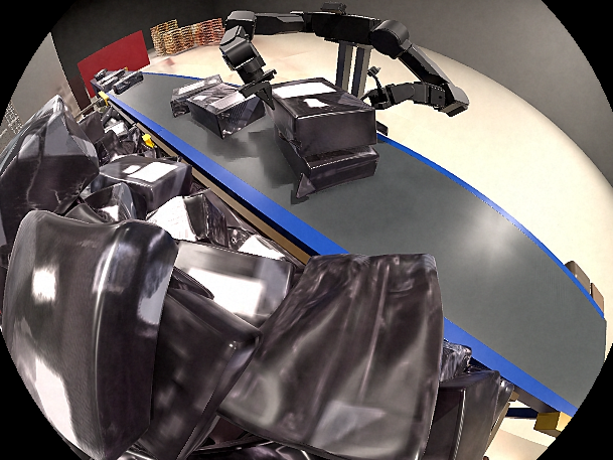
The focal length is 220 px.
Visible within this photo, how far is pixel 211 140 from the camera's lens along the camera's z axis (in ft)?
2.626

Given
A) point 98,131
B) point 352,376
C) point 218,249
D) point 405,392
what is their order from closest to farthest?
point 405,392 → point 352,376 → point 218,249 → point 98,131

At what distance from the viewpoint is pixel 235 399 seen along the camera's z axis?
195 mm

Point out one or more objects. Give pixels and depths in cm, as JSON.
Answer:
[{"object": "boxy black grey parcel", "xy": [209, 112], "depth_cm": 72.3}]

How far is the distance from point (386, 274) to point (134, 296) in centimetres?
34.2

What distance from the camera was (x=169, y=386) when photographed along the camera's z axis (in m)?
0.165

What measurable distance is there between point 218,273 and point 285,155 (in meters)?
0.459

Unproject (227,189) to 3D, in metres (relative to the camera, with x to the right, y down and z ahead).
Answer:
(-0.246, -0.126, 0.665)

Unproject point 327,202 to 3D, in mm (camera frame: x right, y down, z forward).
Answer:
(59, -76, 625)

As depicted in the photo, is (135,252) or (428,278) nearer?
(135,252)

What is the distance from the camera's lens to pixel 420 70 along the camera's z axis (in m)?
0.606

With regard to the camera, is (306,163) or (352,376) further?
(306,163)

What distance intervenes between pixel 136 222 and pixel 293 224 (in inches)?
17.89

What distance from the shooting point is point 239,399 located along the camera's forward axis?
0.640ft

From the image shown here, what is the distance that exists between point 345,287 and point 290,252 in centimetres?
28.1

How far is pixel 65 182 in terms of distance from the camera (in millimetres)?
231

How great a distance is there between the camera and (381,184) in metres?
0.671

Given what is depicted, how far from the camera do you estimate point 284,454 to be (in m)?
0.167
